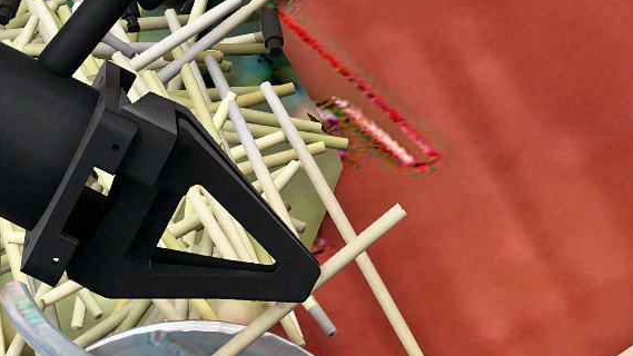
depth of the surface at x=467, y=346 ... 1.151 metres
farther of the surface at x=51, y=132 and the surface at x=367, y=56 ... the surface at x=367, y=56
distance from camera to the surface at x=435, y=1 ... 1.243 metres
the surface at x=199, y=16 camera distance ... 1.231 metres
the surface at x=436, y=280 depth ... 1.169 metres
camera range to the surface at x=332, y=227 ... 1.189 metres
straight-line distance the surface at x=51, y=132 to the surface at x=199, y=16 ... 0.281 metres
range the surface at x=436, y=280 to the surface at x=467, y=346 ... 0.035 metres
